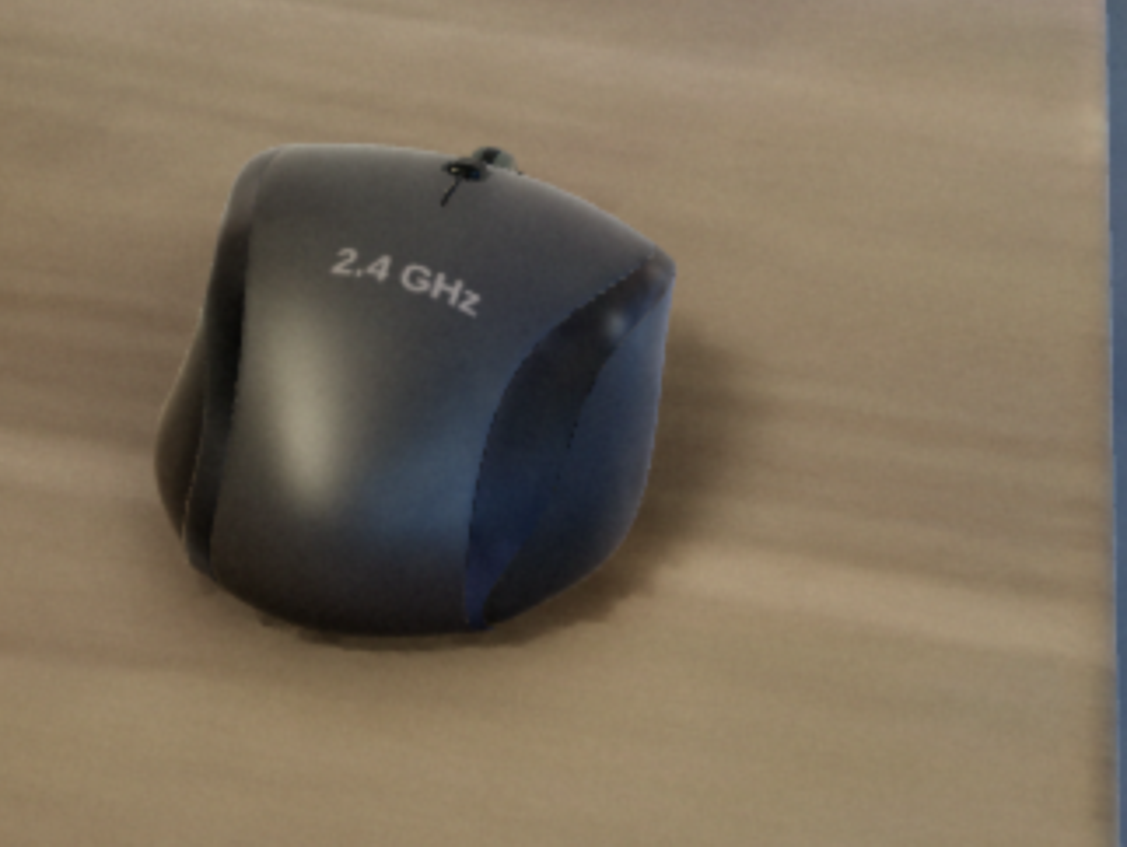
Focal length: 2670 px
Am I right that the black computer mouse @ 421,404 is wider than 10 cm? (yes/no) No.
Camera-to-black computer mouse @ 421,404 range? ~33.8 cm.
